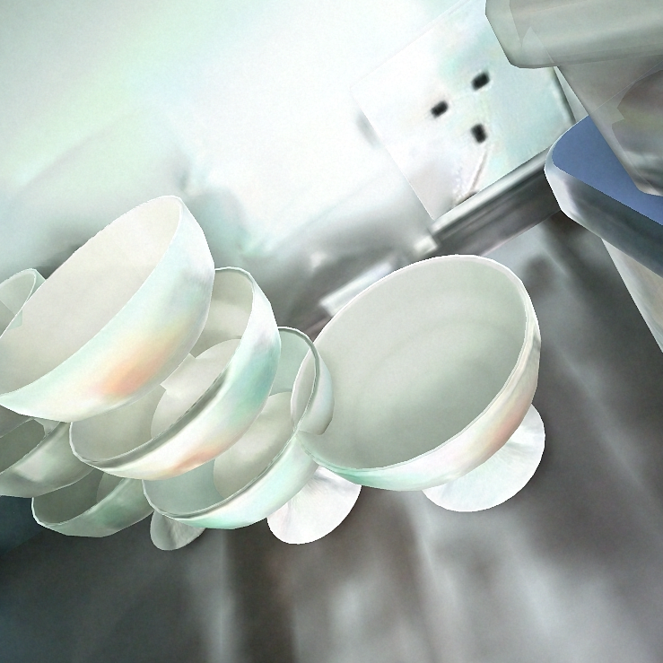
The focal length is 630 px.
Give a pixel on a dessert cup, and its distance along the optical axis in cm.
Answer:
(434, 369), 27.5 cm

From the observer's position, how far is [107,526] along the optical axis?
304mm

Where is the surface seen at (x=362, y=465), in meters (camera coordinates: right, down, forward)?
(0.012, 0.053, 0.247)

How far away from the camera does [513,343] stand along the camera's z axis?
0.247m

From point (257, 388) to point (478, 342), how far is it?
0.096m

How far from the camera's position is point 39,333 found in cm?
26.6

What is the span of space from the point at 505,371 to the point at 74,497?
0.249 m

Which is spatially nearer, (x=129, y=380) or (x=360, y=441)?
(x=129, y=380)

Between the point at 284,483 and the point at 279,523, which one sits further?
the point at 279,523

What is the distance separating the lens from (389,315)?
0.285 metres

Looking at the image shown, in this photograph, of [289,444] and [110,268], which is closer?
[289,444]

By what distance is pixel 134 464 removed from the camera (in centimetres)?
22.5

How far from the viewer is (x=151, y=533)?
1.214 feet

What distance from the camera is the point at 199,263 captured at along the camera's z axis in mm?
221

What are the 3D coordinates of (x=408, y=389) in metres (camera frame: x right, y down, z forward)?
(0.034, 0.026, 0.276)

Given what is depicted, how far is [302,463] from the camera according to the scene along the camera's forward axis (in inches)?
9.85

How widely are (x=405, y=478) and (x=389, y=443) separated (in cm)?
5.0

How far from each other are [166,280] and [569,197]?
125 mm
